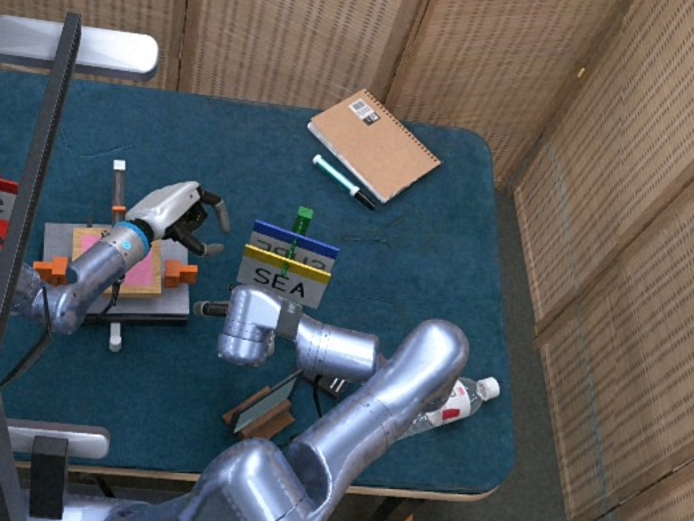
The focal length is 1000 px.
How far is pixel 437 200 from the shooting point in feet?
5.974

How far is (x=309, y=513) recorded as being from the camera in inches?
37.76

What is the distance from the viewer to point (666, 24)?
2055 millimetres

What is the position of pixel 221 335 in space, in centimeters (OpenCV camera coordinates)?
(-13.9, 8.3, 110.4)

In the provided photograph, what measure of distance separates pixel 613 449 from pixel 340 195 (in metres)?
0.868

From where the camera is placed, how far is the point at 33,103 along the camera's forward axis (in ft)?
5.689

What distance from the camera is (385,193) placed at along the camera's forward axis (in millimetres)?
1782

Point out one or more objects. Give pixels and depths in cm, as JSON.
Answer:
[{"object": "brown spiral notebook", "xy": [394, 152], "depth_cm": 184.1}, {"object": "brown wooden rack", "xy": [263, 427], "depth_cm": 151.8}]

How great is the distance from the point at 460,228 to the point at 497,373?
0.926 ft

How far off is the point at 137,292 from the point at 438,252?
0.554 meters

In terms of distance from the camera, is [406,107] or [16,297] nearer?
[16,297]

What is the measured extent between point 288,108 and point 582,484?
43.64 inches

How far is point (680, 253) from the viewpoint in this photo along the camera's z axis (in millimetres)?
1955

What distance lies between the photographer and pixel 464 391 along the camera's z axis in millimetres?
1569

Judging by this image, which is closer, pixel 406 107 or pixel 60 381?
pixel 60 381

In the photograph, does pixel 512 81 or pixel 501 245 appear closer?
pixel 512 81

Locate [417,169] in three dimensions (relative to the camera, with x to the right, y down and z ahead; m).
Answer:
(0.129, -0.165, 1.832)

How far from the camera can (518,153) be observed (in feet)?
8.745
